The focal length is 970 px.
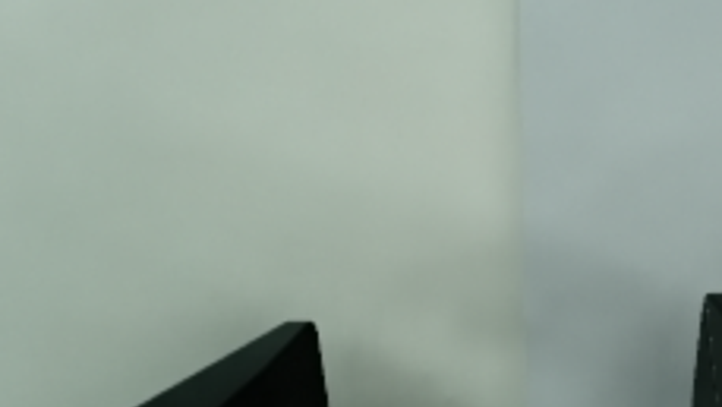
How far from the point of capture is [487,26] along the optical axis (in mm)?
99

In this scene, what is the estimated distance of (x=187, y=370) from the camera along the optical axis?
0.104 m

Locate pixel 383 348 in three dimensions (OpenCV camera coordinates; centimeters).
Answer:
(0.2, 1.5, 10.0)

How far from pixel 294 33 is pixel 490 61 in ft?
0.066

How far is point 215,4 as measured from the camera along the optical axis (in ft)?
0.343

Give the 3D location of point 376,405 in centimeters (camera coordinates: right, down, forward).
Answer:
(0.2, 2.1, 10.0)

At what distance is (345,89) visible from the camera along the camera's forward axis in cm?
10.2

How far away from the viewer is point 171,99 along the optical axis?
105 millimetres

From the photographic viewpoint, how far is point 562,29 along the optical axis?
0.316 ft

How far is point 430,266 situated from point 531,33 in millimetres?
26

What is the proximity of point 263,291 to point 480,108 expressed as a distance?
0.029m

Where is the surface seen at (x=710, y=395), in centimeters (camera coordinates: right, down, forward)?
(3.0, 1.7, 8.0)

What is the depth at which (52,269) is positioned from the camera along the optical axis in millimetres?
107

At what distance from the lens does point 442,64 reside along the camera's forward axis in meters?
0.100

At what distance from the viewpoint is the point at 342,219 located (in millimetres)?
102
